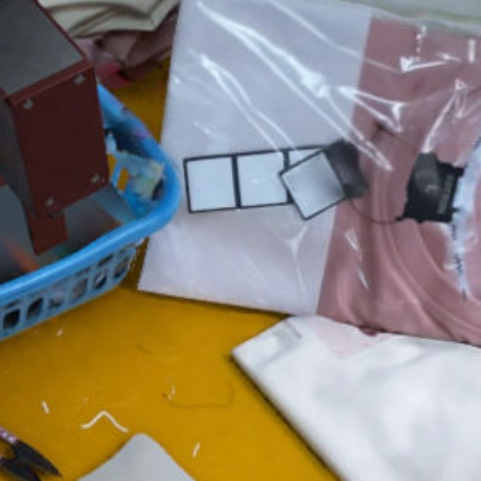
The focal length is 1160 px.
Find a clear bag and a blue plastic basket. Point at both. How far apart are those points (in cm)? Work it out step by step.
Clear bag: at (397, 138), depth ≈ 82.5 cm
Blue plastic basket: at (153, 196), depth ≈ 82.8 cm
Difference in the image plane ≈ 17.9 cm
Depth difference = 82.8 - 82.5 = 0.3 cm
Distance = √(difference in the image plane² + depth difference²) = √(17.9² + 0.3²) = 17.9 cm
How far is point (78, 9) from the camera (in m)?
0.96
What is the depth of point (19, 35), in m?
0.54
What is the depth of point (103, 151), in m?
0.57
